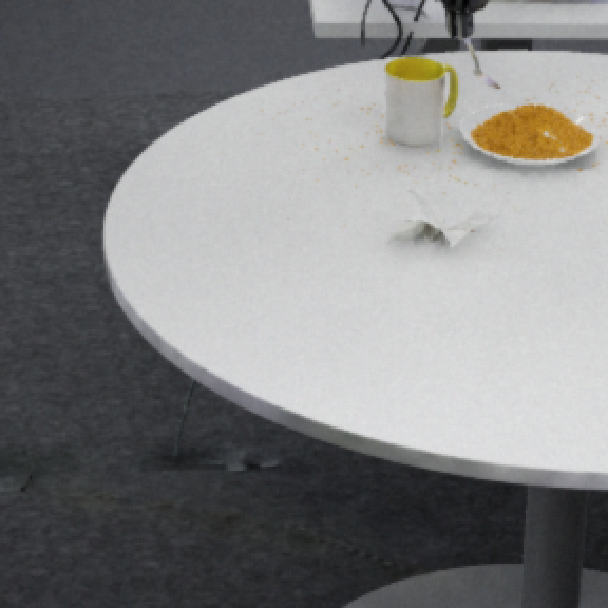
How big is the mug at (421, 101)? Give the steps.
Real size ≈ 12.6 cm
Opposite edges: (421, 57), (421, 147)
Size in pixels = 147 − 57 = 90 px
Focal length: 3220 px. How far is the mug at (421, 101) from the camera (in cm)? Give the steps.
Distance = focal length × real size / size in pixels = 3220 × 12.6 / 90 = 450.8 cm
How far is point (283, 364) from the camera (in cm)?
373.2
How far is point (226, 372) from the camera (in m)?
3.706
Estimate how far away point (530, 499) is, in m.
4.237
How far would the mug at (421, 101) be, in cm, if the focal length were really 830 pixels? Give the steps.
Distance = focal length × real size / size in pixels = 830 × 12.6 / 90 = 116.2 cm
